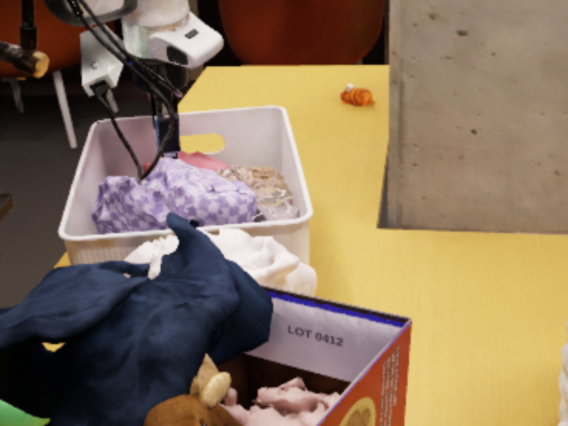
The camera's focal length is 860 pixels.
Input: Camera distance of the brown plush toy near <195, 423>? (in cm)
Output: 49.6
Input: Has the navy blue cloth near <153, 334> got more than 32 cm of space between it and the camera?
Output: yep
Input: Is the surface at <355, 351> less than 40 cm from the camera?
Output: nope
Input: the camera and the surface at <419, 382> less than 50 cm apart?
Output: nope
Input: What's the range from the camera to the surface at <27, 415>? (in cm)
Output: 84.4
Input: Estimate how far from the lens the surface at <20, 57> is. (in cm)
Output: 131.3
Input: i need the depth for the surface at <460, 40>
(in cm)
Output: 113.7
